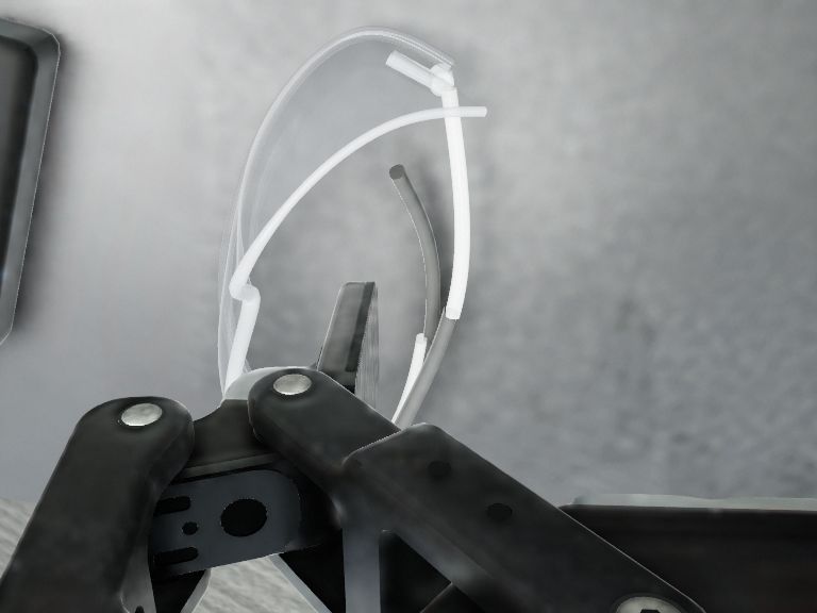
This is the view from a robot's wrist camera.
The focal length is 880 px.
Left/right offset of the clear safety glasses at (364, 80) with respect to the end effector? 5.1 centimetres to the left
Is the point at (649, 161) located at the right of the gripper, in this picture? yep
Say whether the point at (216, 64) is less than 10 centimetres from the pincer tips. nope
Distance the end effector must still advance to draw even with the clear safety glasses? roughly 6.1 centimetres
